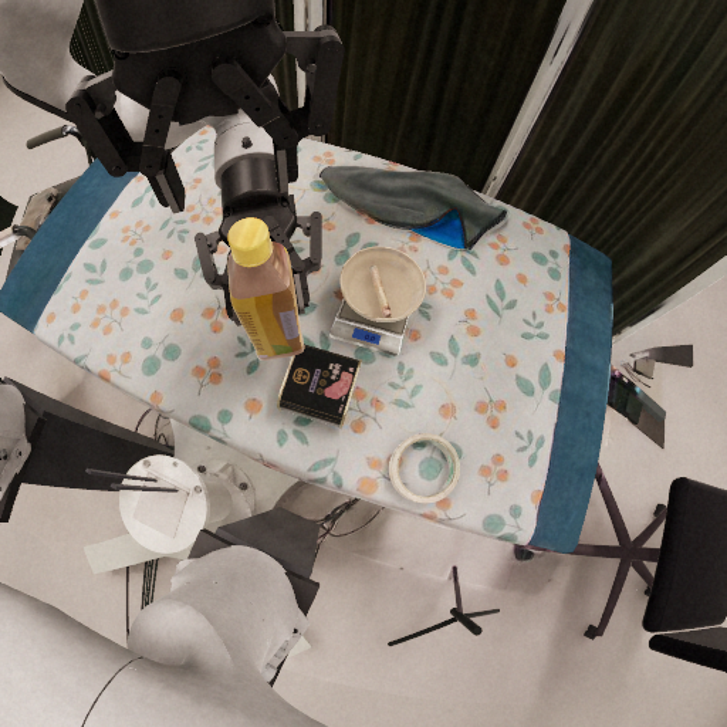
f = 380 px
From this vantage point, how far off is the black can seen at (x=311, y=371)?
[A] 18.7 in [B] 35.2 in
Answer:
[A] 18.7 in
From this vantage point, how far off is the chair seen at (x=692, y=545)?
[A] 16.2 in [B] 9.7 in [C] 45.6 in [D] 27.2 in
Answer:
[D] 27.2 in
From this vantage point, how far off is the bottle seen at (x=256, y=294)?
[A] 2.6 in [B] 5.5 in [C] 1.2 in [D] 11.6 in
Answer:
[D] 11.6 in
